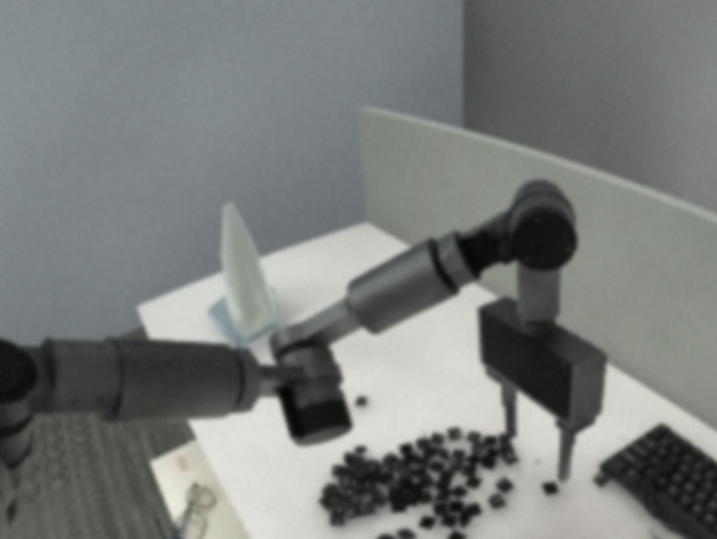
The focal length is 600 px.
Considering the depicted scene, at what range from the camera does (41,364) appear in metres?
0.408

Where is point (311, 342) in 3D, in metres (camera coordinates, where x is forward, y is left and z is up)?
(0.606, 0.048, -0.072)

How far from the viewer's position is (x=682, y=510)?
0.585 meters

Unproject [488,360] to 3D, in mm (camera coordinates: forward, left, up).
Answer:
(668, -149, -104)

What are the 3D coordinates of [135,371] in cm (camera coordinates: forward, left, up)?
(43.5, 17.2, -6.7)

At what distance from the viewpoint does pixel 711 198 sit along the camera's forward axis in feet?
6.951

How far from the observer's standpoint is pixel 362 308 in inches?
21.96

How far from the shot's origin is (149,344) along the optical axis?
0.461 meters

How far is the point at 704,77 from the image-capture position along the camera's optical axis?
6.577ft

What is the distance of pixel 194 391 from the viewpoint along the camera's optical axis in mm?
471

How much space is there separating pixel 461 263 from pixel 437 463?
338 millimetres

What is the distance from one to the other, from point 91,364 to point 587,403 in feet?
1.484

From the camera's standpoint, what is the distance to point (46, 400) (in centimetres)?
38.7

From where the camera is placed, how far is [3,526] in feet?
1.101
